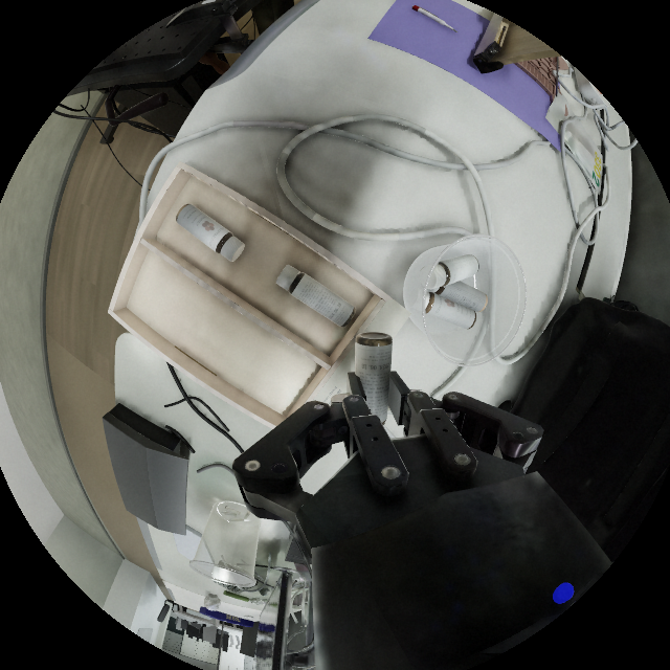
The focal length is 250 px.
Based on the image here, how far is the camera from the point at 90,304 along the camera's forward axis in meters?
0.89

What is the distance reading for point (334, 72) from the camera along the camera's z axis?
16.8 cm

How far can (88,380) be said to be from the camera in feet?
3.35

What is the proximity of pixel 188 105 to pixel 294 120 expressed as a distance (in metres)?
0.63

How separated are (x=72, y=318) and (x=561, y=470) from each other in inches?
80.19

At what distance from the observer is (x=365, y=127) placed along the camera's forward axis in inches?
7.67

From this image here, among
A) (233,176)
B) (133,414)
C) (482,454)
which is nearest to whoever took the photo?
(482,454)

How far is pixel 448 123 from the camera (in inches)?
7.54

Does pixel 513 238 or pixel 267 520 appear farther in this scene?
pixel 267 520

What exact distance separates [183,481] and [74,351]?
1.60 m

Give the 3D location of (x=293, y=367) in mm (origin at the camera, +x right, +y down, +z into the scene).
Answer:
(-44, 35, 262)

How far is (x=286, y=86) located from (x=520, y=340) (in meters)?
0.44

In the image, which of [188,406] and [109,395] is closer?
[188,406]

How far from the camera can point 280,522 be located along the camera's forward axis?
368 mm

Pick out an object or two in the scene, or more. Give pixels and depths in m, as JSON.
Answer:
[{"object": "small bottle", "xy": [292, 277], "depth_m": 0.215}, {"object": "clear round container", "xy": [479, 347], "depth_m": 0.220}, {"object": "dark grey angular box", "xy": [152, 497], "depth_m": 0.275}, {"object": "light grey cable", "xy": [283, 123], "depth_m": 0.182}]

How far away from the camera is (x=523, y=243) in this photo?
238 mm

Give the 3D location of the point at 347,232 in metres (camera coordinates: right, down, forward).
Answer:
(0.011, -0.089, 0.205)

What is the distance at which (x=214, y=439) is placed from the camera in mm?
298
